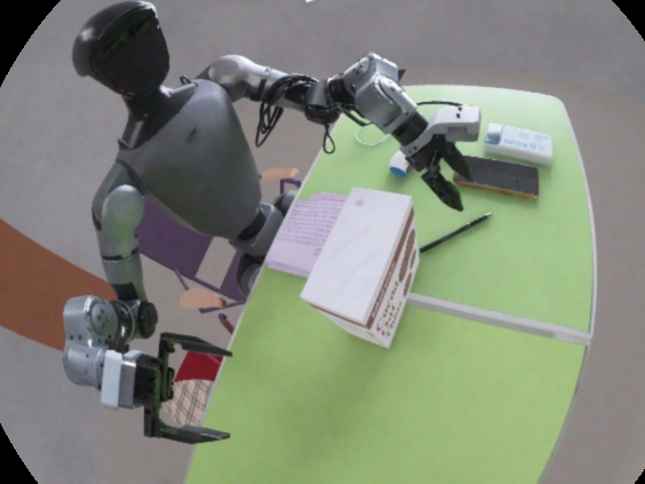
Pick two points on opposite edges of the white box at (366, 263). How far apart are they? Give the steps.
Physical size ≈ 16.9 cm
Opposite edges: (341, 328), (395, 193)
Size in the image = √((395 − 341)² + (328 − 193)²) = 145 px
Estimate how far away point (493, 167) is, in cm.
40.3
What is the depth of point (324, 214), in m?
0.518
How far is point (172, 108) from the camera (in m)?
0.276
